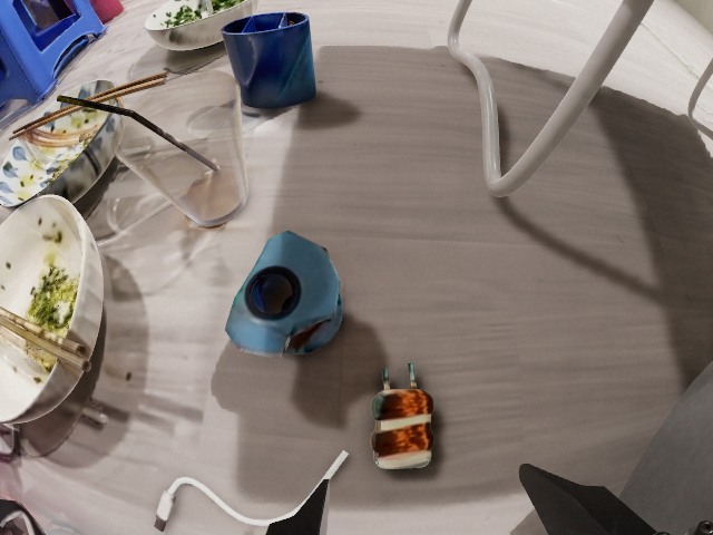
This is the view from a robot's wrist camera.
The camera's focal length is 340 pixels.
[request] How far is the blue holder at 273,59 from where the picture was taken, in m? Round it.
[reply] It's roughly 0.28 m from the lens.
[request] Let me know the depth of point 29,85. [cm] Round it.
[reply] About 36 cm.
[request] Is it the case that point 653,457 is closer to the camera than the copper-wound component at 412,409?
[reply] Yes.
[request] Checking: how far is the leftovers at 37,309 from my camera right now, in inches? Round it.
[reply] The camera is 9 in from the leftovers at 37,309.
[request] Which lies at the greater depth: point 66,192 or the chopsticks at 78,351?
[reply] My answer is point 66,192.
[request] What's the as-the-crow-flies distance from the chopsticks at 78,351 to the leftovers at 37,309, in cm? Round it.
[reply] Somewhere around 16 cm.
